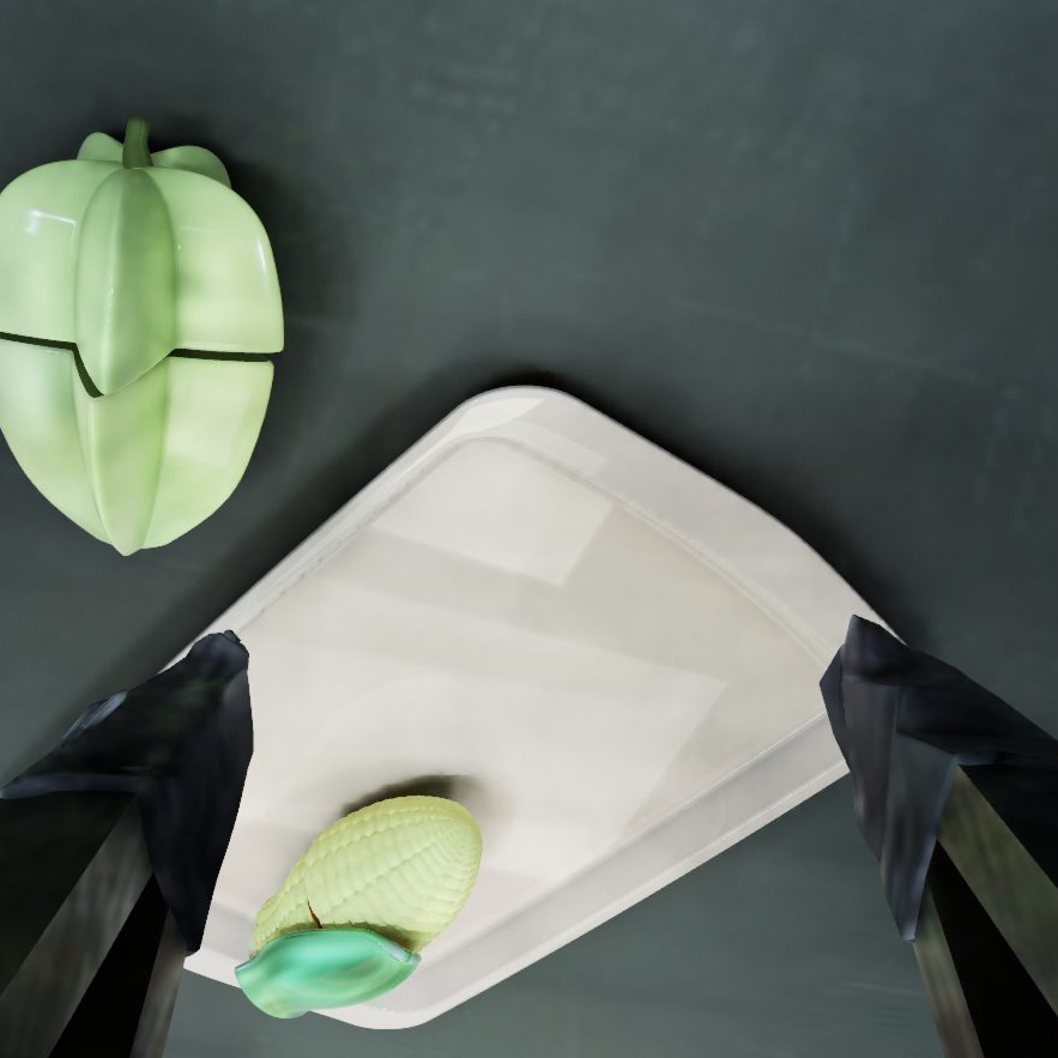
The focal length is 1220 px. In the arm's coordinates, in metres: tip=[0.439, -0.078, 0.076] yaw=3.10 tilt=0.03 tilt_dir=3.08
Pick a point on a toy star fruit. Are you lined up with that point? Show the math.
Toy star fruit: pixel (100, 280)
Going straight down, the gripper lands at: (513, 192)
Gap right in the image ≈ -0.062 m
Gap up in the image ≈ 0.007 m (as if seen from straight overhead; perspective puts the point's pixel below the landing spot)
Image right, in the arm's axes = (cos(yaw), sin(yaw)) = (cos(3.10), sin(3.10)) = (-0.999, 0.042)
Image up, in the arm's axes = (-sin(yaw), cos(yaw)) = (-0.042, -0.999)
Move = gap right × image right + gap up × image up = -0.062 × (-0.999, 0.042) + 0.007 × (-0.042, -0.999) = (0.062, -0.010) m
Goal = tip + move = (0.439, -0.078) + (0.062, -0.010) = (0.501, -0.088) m
Length of the move = √(0.062² + (-0.010)²) = 0.063 m
Lined up (within 0.02 m)? 0.063 ≥ 0.02, so no
